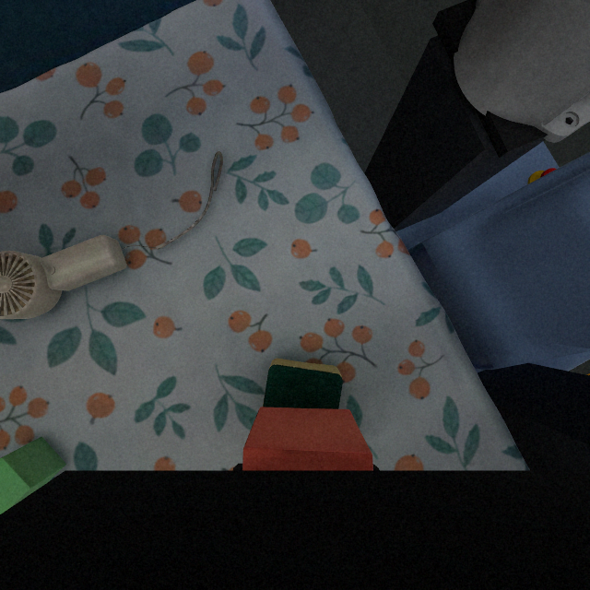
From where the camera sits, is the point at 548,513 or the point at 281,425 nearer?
the point at 548,513

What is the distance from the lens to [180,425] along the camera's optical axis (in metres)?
0.274

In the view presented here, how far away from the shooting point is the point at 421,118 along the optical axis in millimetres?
367

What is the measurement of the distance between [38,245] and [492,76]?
489mm

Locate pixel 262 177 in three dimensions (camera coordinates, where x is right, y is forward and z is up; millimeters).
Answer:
(-35, 292, 126)

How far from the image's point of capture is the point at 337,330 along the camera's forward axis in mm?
280

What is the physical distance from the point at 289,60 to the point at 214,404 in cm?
37.7

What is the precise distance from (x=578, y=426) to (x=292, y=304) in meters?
0.408

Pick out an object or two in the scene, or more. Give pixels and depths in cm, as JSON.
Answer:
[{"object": "beige mini fan", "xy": [26, 290], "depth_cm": 25.1}]

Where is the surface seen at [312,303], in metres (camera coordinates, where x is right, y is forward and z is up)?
(0.019, 0.282, -0.009)

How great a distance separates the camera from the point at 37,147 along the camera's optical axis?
0.967 feet

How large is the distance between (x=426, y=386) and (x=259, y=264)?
21.1 centimetres

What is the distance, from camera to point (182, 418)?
274 millimetres

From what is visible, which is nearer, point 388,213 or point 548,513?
point 548,513

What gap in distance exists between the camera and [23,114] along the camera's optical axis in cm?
29.7

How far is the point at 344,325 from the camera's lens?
281 millimetres

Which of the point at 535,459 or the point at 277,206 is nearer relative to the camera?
the point at 277,206

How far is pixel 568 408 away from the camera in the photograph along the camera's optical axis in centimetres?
39.0
